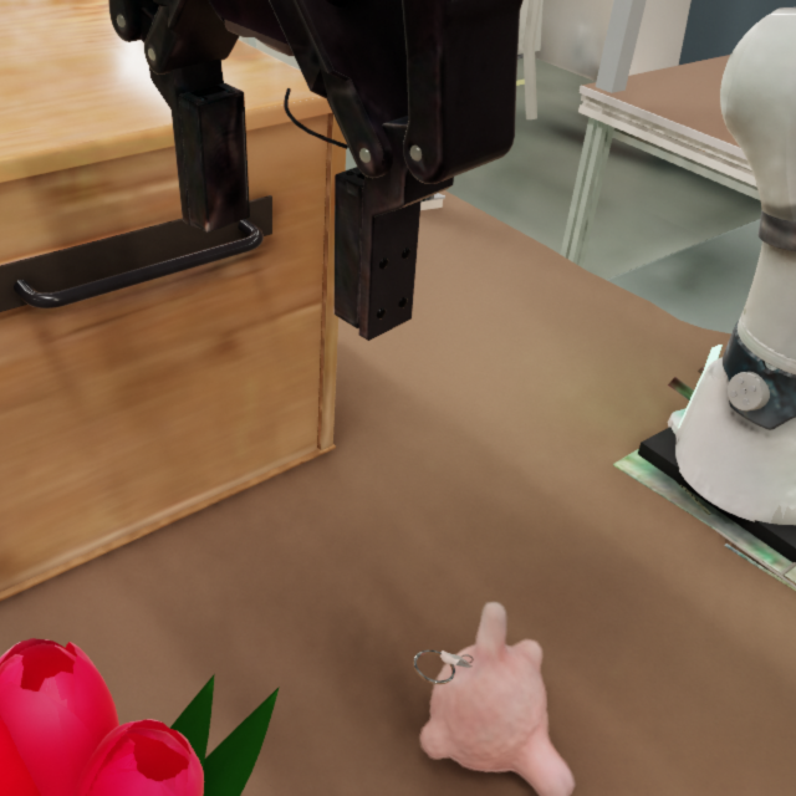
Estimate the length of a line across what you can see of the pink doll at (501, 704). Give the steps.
Actual size ≈ 7.9 cm
Endpoints: (424, 724), (546, 694)
Apparent size = √((546 − 424)² + (724 − 694)²) = 126 px
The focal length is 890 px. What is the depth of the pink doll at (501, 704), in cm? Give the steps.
Depth = focal length × actual size ÷ apparent size = 890 × 7.9 ÷ 126 = 55.8 cm
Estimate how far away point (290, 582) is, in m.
0.698
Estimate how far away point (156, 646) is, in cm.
64.3
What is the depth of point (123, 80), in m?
0.617
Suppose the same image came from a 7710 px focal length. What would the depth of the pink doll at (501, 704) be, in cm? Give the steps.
Depth = focal length × actual size ÷ apparent size = 7710 × 7.9 ÷ 126 = 483.4 cm
